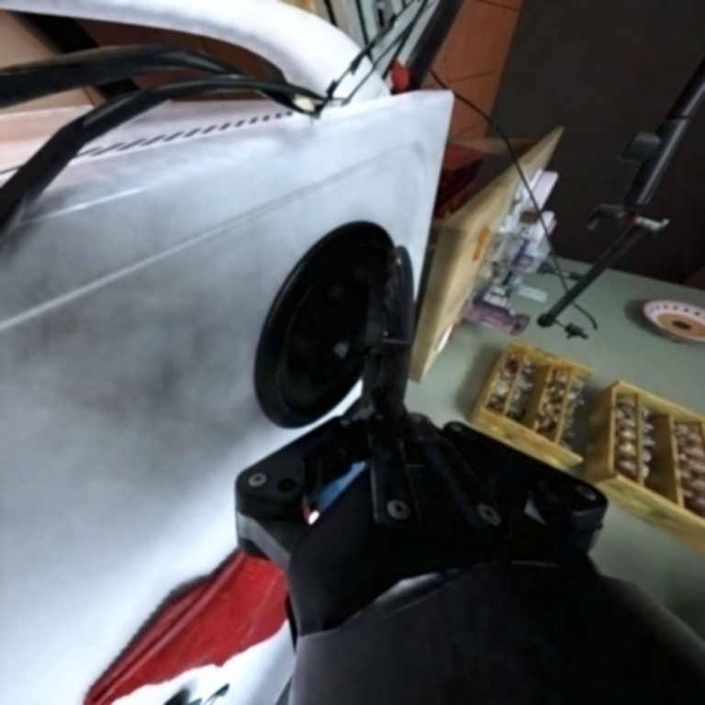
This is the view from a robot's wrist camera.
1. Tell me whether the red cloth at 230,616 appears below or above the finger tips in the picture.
Below.
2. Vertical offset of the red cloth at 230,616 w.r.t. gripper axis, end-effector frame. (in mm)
Down by 257 millimetres.
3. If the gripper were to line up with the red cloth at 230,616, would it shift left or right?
Left.
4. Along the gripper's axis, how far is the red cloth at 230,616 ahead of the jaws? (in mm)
25 millimetres.
